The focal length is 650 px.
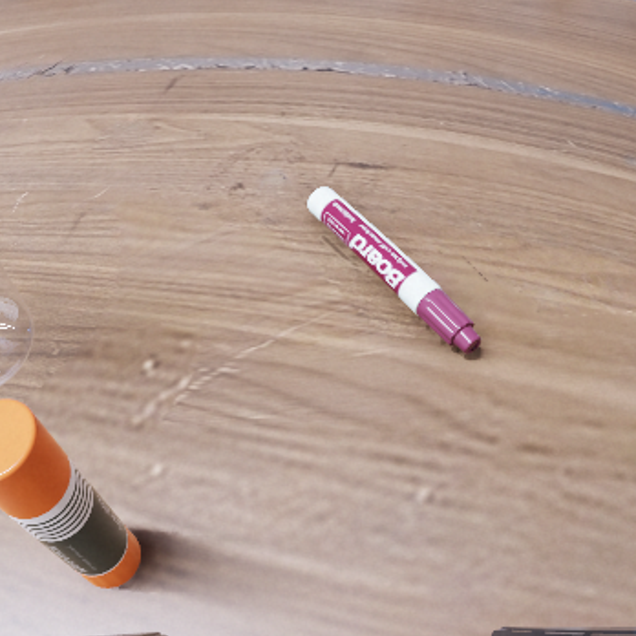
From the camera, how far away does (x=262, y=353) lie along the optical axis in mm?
300

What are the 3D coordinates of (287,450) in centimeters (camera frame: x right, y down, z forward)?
(-1.3, 5.5, 26.7)

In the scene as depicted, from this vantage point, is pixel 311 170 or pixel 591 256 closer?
pixel 591 256

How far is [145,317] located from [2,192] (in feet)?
0.568

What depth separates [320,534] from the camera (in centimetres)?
24.3

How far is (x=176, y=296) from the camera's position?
1.069 feet

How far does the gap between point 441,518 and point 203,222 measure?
21.0cm

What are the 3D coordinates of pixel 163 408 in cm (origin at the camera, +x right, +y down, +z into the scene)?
(-7.0, 4.0, 28.4)

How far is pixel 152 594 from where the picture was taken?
9.02 inches

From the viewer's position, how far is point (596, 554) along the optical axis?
0.759ft

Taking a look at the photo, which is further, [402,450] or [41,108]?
[41,108]

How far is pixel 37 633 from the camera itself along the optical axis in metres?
0.219

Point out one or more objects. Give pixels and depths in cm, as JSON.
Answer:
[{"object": "dark red marker", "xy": [370, 253], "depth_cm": 31.8}, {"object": "glue stick", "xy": [97, 525], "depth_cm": 19.9}]

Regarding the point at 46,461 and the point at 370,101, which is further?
the point at 370,101

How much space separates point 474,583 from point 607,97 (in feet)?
1.242

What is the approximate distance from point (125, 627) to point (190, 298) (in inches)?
6.50

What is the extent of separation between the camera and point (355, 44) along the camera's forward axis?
19.28 inches

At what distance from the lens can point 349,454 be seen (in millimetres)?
265
